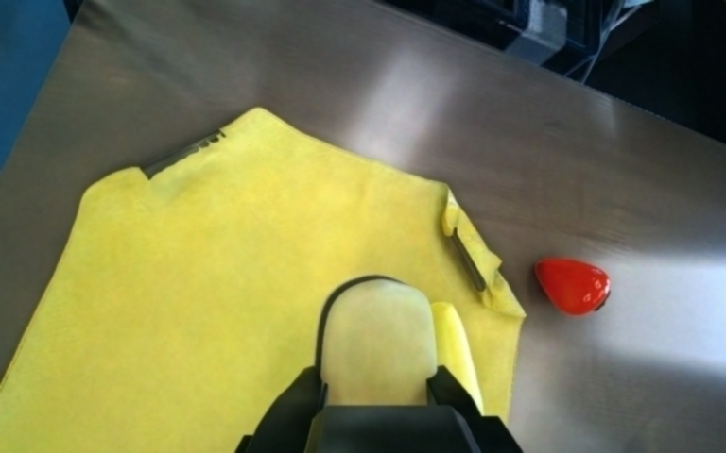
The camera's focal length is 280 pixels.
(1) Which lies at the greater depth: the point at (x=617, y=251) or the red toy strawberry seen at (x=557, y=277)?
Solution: point at (x=617, y=251)
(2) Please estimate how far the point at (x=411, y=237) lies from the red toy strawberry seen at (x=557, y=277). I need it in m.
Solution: 0.111
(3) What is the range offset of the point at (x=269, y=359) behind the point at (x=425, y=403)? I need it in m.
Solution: 0.070
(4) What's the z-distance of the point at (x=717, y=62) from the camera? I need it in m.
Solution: 0.348
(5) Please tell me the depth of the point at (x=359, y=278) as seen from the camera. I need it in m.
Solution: 0.116
